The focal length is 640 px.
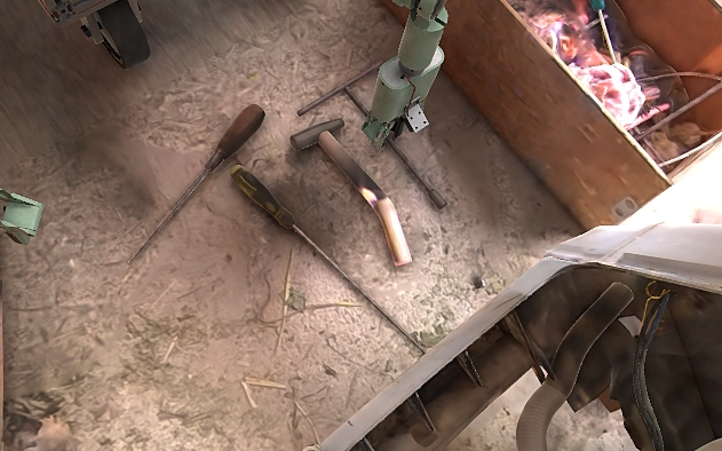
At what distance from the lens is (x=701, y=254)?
0.612 metres

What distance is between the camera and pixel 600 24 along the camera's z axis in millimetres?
1114

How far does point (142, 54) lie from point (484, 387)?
2.352ft

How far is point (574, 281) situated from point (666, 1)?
1.808 feet

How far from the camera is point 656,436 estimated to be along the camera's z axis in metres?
0.636

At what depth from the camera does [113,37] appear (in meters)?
0.964

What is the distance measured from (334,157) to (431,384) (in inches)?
18.00

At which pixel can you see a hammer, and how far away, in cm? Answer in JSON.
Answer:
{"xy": [391, 230], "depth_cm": 100.5}

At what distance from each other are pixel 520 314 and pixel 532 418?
0.118 meters

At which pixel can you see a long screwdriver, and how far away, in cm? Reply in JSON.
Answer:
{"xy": [256, 187], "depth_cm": 100.9}

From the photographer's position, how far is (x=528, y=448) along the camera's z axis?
27.41 inches

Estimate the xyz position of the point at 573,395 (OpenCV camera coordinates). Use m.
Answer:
(0.245, 0.196, 0.730)

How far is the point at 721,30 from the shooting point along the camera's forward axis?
1.006 metres

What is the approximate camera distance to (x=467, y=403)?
69.2 cm

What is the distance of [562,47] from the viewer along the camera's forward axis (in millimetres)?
1101

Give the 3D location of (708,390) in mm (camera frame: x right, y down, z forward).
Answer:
(447, 213, 818)

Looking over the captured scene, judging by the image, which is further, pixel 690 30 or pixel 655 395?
pixel 690 30
